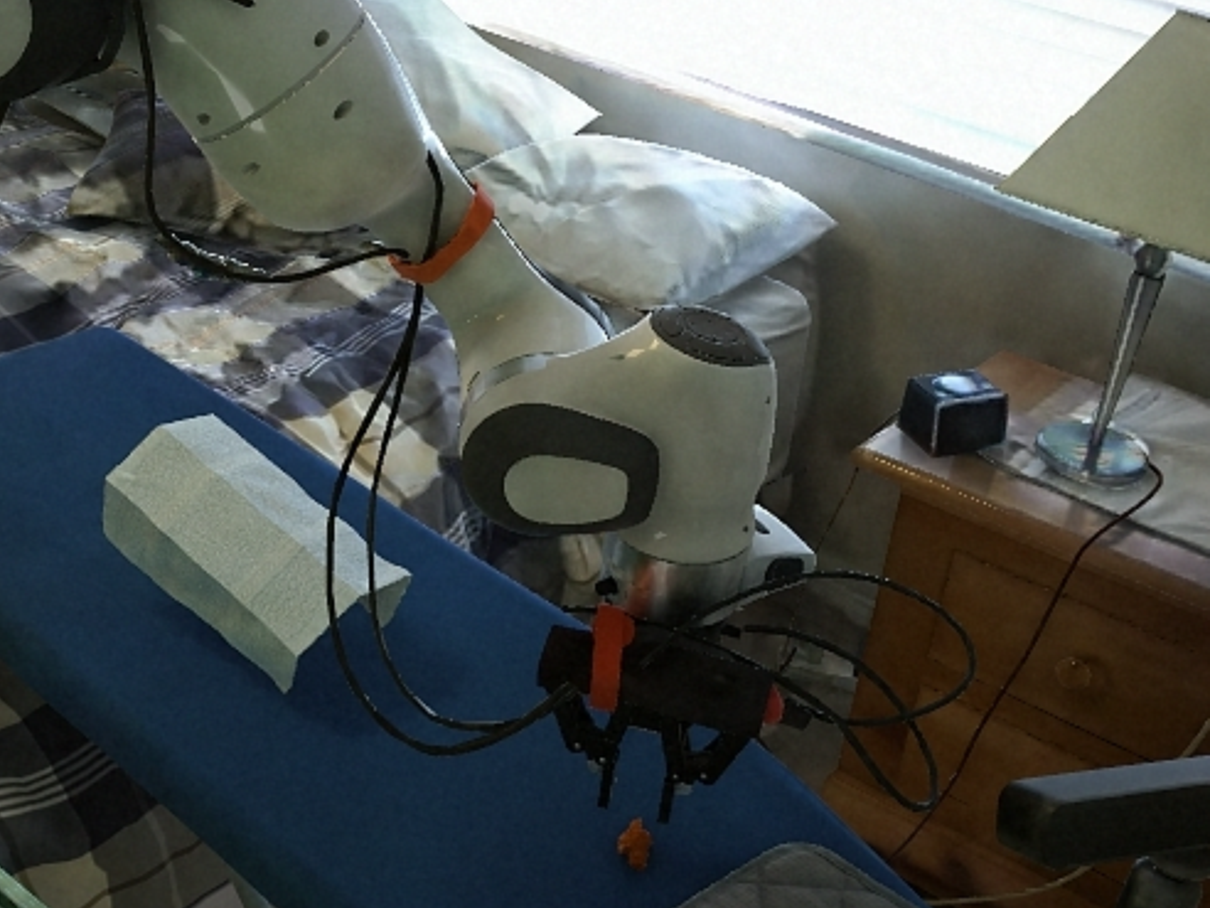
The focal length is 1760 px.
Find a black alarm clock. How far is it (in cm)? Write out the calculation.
Position in the image: (972, 422)
Endpoints: (897, 420), (1008, 406)
Size in the image = sqrt((1008 - 897)**2 + (420 - 406)**2) = 112 px
True size ~ 12.9 cm
Depth = focal length * true size / size in the image = 1760 * 12.9 / 112 = 202.7 cm
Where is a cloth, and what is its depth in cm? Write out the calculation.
Position in the image: (183, 490)
Endpoints: (181, 602), (288, 477)
Size in the image = sqrt((288 - 181)**2 + (602 - 477)**2) = 165 px
True size ~ 12.8 cm
Depth = focal length * true size / size in the image = 1760 * 12.8 / 165 = 136.5 cm
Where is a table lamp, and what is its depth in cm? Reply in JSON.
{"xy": [1149, 178], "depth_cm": 179.5}
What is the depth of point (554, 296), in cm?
105.8
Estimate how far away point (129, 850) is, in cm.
176.6
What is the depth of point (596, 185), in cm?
234.0
